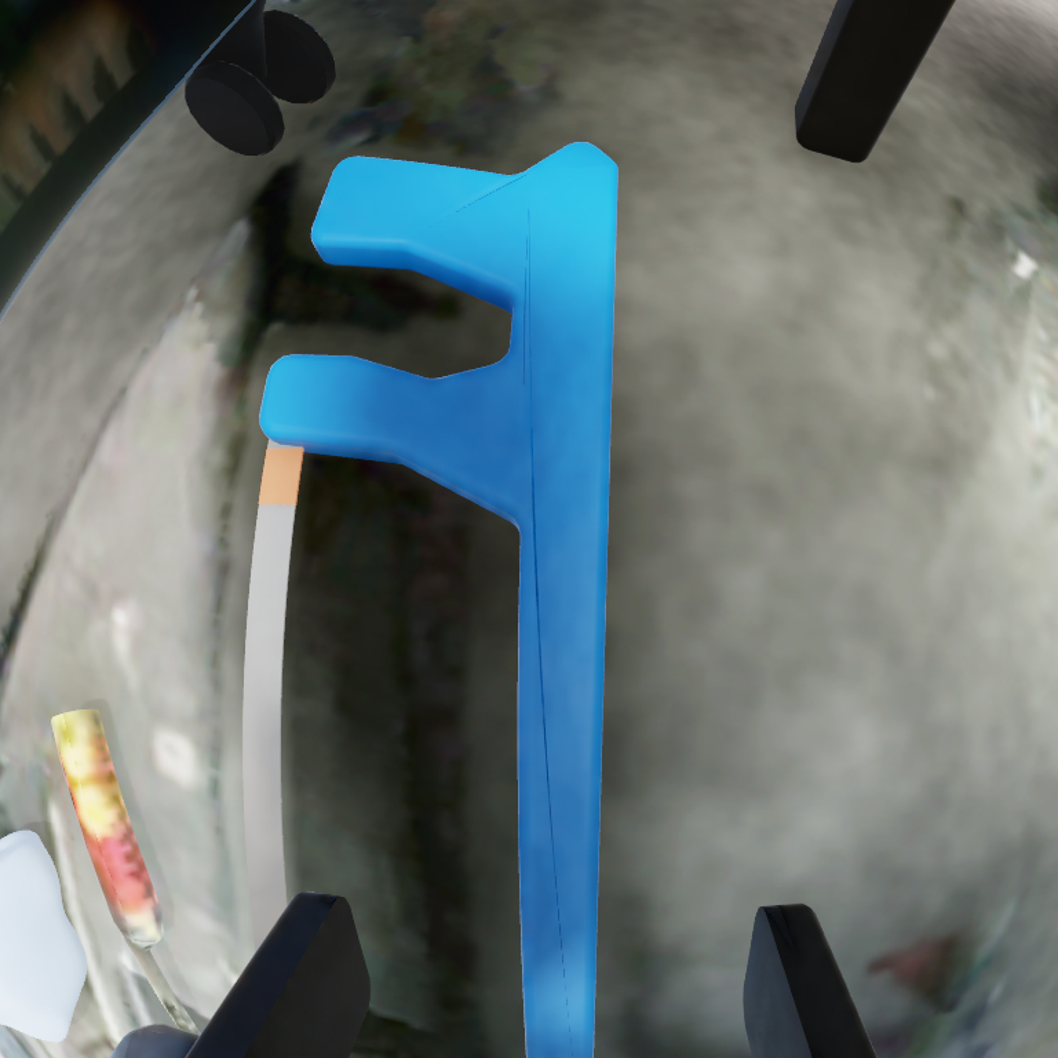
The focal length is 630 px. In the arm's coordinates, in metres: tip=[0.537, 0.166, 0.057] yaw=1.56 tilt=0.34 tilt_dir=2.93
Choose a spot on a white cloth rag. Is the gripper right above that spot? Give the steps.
White cloth rag: at (15, 887)
Spot straight below the gripper: (556, 819)
Offset right in the picture ≈ -0.176 m
Offset up in the picture ≈ -0.048 m
Picture right, in the arm's axes = (cos(yaw), sin(yaw)) = (cos(1.56), sin(1.56)) = (0.011, 1.000)
Picture up, in the arm's axes = (-sin(yaw), cos(yaw)) = (-1.000, 0.011)
Move = offset right * picture right + offset up * picture up = -0.176 * (0.011, 1.000) + (-0.048) * (-1.000, 0.011) = (0.046, -0.177) m
Goal = tip + move = (0.537, 0.166) + (0.046, -0.177) = (0.583, -0.011) m
Length of the move = sqrt(0.046^2 + (-0.177)^2) = 0.183 m
Lined up (within 0.02 m)? 0.183 >= 0.02, so no
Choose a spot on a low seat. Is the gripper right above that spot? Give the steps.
Low seat: at (835, 99)
Spot straight below the gripper: (556, 819)
Offset right in the picture ≈ 0.096 m
Offset up in the picture ≈ 0.233 m
Picture right, in the arm's axes = (cos(yaw), sin(yaw)) = (cos(1.56), sin(1.56)) = (0.011, 1.000)
Picture up, in the arm's axes = (-sin(yaw), cos(yaw)) = (-1.000, 0.011)
Move = offset right * picture right + offset up * picture up = 0.096 * (0.011, 1.000) + 0.233 * (-1.000, 0.011) = (-0.232, 0.099) m
Goal = tip + move = (0.537, 0.166) + (-0.232, 0.099) = (0.305, 0.265) m
Length of the move = sqrt((-0.232)^2 + 0.099^2) = 0.252 m
Lined up (within 0.02 m)? 0.252 >= 0.02, so no
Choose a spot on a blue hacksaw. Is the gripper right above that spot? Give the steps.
Blue hacksaw: at (415, 219)
Spot straight below the gripper: (556, 819)
Offset right in the picture ≈ -0.048 m
Offset up in the picture ≈ 0.173 m
Picture right, in the arm's axes = (cos(yaw), sin(yaw)) = (cos(1.56), sin(1.56)) = (0.011, 1.000)
Picture up, in the arm's axes = (-sin(yaw), cos(yaw)) = (-1.000, 0.011)
Move = offset right * picture right + offset up * picture up = -0.048 * (0.011, 1.000) + 0.173 * (-1.000, 0.011) = (-0.174, -0.046) m
Goal = tip + move = (0.537, 0.166) + (-0.174, -0.046) = (0.363, 0.120) m
Length of the move = sqrt((-0.174)^2 + (-0.046)^2) = 0.180 m
Lined up (within 0.02 m)? 0.180 >= 0.02, so no
